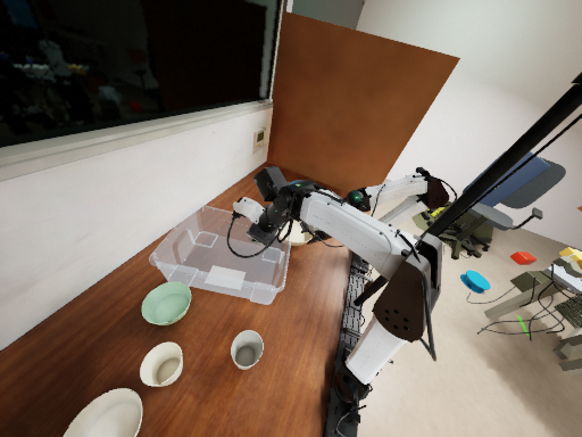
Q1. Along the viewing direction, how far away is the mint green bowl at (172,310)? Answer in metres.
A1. Its depth is about 0.557 m.

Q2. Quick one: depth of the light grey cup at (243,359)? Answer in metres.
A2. That's 0.509 m.

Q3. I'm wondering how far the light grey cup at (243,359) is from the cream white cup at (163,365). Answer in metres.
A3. Just about 0.193 m.

